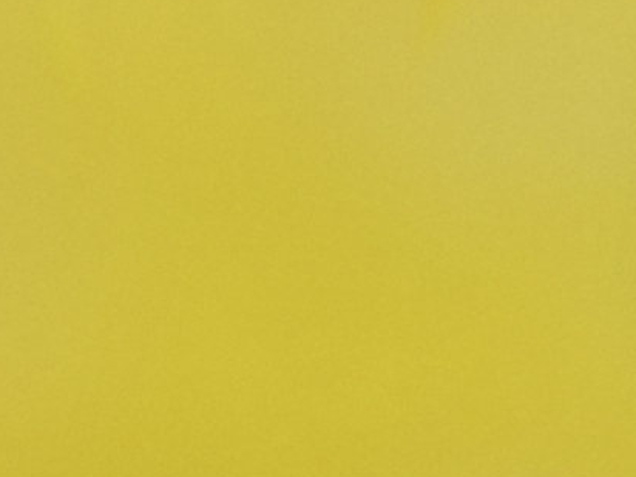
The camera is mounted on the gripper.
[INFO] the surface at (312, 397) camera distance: 18.3 cm
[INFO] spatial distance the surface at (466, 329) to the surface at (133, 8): 5.2 cm
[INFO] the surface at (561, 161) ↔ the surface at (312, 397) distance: 4.0 cm
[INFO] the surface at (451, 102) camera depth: 17.4 cm
